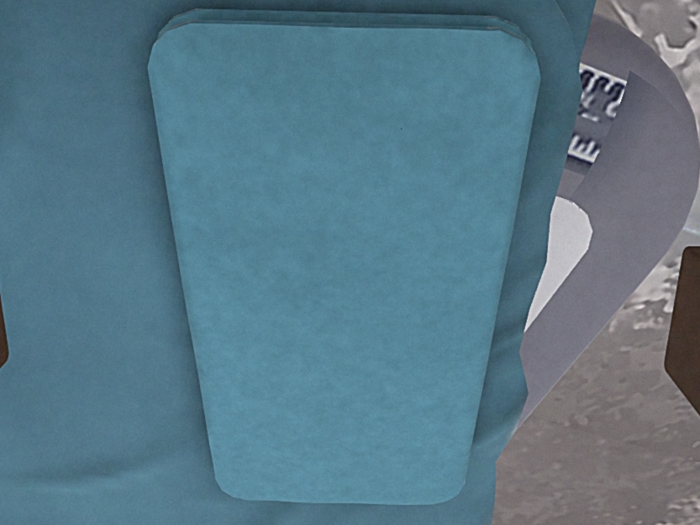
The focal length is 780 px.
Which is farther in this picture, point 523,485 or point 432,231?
point 523,485

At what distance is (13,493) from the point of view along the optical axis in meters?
0.201

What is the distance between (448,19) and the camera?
4.48 inches

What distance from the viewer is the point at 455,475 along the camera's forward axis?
0.179 metres

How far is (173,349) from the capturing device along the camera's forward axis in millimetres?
165

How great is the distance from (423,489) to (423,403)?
0.100ft

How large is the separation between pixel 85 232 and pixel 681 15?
98.2 cm

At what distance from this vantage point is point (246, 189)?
0.127 meters

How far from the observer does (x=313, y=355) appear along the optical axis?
152mm

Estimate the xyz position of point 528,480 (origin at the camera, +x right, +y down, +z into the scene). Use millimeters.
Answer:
(367, 446, 1603)

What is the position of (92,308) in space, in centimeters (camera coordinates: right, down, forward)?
(-5.1, 0.9, 15.7)

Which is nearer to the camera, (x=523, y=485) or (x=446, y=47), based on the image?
(x=446, y=47)

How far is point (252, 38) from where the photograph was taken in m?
0.111

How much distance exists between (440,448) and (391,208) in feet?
0.220

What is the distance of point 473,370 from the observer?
15.6cm

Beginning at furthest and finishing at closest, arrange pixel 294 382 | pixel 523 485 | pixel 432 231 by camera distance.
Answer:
pixel 523 485 > pixel 294 382 > pixel 432 231

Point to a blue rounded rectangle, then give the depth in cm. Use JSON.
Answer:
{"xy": [292, 249], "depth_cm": 13.5}

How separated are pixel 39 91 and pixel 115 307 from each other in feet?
0.155
